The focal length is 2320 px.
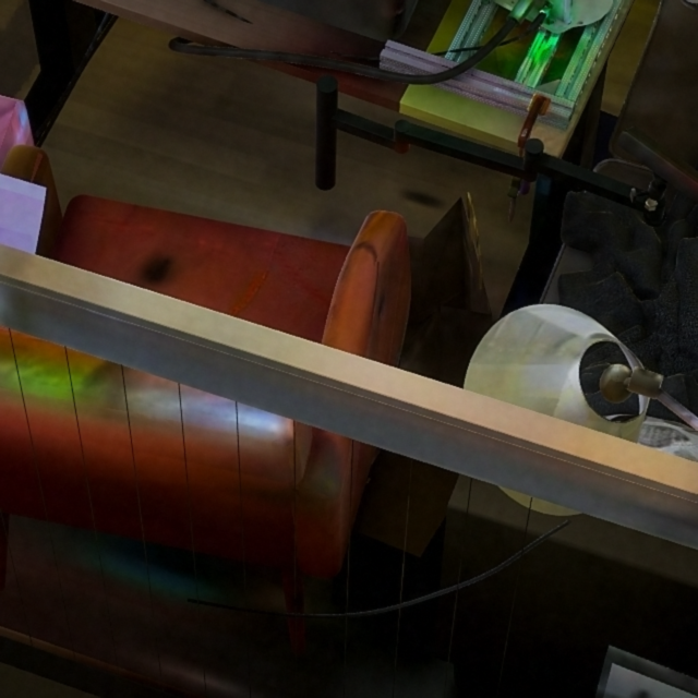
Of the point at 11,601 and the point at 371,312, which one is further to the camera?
the point at 11,601

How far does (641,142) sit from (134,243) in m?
1.066

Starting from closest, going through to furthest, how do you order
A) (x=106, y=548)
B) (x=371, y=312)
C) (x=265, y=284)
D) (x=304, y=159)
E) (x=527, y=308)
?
1. (x=527, y=308)
2. (x=371, y=312)
3. (x=265, y=284)
4. (x=106, y=548)
5. (x=304, y=159)

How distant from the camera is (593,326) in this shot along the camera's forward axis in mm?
3248

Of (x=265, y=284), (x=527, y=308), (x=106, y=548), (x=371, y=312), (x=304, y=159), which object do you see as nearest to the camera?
(x=527, y=308)

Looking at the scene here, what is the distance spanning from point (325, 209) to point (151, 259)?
74.2 cm

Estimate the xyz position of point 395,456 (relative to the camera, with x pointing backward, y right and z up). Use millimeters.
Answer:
(-4111, 82, -191)

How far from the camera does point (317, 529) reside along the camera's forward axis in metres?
3.724

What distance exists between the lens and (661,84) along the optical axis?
438.3cm

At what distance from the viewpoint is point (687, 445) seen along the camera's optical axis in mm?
3644

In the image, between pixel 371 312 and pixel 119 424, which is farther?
pixel 371 312

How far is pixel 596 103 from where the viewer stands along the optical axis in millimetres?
4281

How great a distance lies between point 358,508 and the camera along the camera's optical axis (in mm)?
4054

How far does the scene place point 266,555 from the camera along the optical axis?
395.0 centimetres

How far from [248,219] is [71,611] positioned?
0.940 m

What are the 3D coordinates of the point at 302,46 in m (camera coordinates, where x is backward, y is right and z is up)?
(-4.040, -0.081, 0.528)

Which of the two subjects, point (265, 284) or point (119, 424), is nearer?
point (119, 424)

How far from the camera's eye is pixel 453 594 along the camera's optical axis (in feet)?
12.657

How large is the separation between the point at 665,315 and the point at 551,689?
678mm

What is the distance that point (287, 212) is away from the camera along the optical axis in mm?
4770

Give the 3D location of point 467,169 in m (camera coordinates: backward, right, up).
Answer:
(-4.836, 0.247, 0.374)

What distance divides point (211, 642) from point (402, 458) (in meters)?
0.511

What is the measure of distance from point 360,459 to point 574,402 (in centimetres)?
82.8
